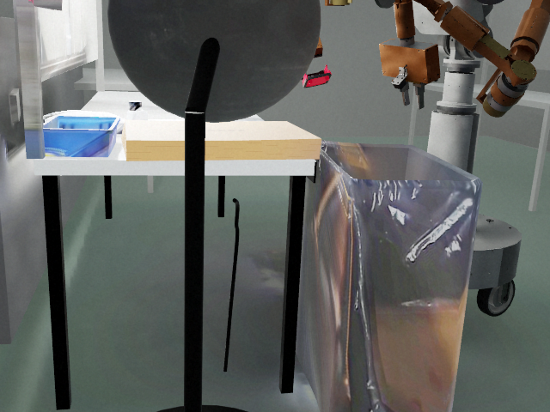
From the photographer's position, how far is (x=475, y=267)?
1.995 metres

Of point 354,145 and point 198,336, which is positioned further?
point 354,145

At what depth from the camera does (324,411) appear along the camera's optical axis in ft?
5.247

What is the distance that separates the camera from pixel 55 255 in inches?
59.00

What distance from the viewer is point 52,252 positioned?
1496 millimetres

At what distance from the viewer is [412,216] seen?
1.408 metres

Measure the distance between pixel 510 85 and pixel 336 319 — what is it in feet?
2.241

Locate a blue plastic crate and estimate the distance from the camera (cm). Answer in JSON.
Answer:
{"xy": [56, 133], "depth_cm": 143.8}

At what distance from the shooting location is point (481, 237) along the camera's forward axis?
83.28 inches

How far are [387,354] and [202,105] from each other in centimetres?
77.8

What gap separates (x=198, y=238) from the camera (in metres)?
1.268

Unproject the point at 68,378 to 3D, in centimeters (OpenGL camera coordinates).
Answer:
(-55.1, -46.2, -159.5)

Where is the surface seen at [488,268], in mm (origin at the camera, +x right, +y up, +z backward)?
(718, -209, -2010)

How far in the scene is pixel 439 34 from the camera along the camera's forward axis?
2.077 m

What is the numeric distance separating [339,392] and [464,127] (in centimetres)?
103.2

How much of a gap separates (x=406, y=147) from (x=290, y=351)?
2.378 feet

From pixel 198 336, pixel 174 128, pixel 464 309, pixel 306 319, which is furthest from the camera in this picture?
pixel 306 319

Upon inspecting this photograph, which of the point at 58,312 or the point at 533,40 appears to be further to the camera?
the point at 58,312
